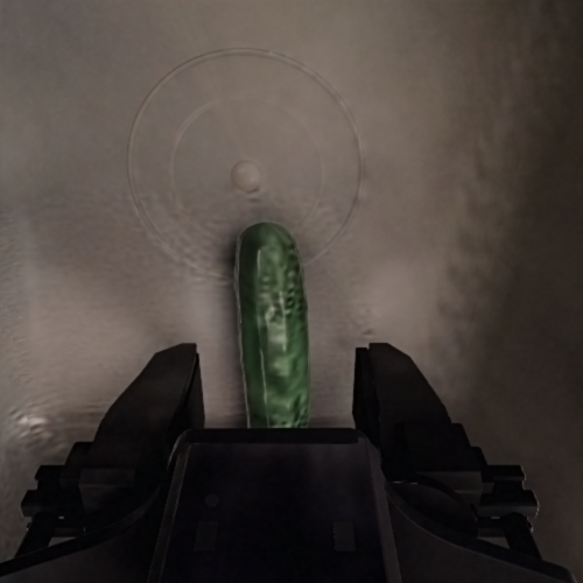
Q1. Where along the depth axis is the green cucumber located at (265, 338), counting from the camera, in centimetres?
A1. 14.7 cm from the camera.

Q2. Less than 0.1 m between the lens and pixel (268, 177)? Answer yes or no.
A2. No

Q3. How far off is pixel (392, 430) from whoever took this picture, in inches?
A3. Close to 4.6 in.

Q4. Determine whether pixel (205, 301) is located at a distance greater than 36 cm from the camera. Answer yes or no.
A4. No

